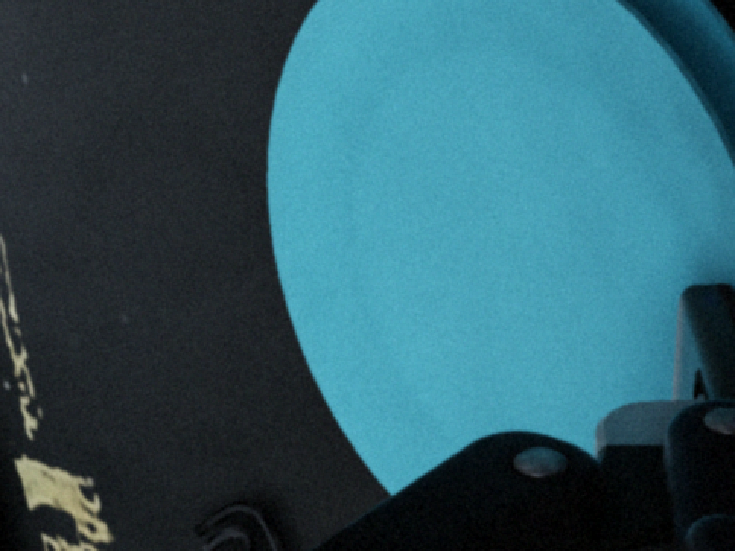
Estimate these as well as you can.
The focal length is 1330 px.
Is it the case that the spot at (693,454) lies farther from the camera than the spot at (222,254)?
A. Yes
B. No
B
Checking: how far is the spot at (98,516) from my camera right now?
A. 392 mm
B. 195 mm
A
what is distance of the spot at (671,235) to the camera
A. 171 mm
B. 97 mm
A
What distance is the spot at (542,291) from the camera at?
A. 192 mm
B. 406 mm
A
please estimate depth for the spot at (571,522)
A. 52 mm
B. 113 mm
C. 23 mm
B
If you measured straight from the spot at (222,254) to the spot at (542,291) with a ruler, what would you get?
A. 124 mm
B. 218 mm
A
The spot at (693,454) to the spot at (434,46), how far?
A. 194 mm
B. 95 mm
B
